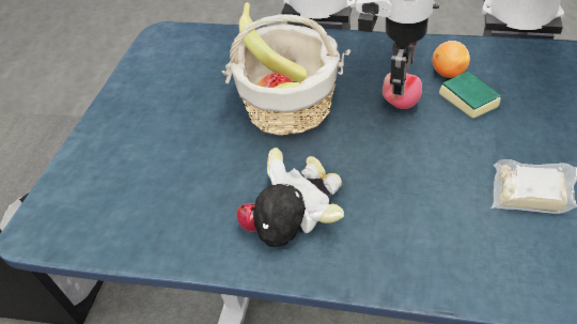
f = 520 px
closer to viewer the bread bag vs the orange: the bread bag
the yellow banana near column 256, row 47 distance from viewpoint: 102.0 cm
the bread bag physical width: 8.2 cm
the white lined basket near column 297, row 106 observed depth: 94.2 cm
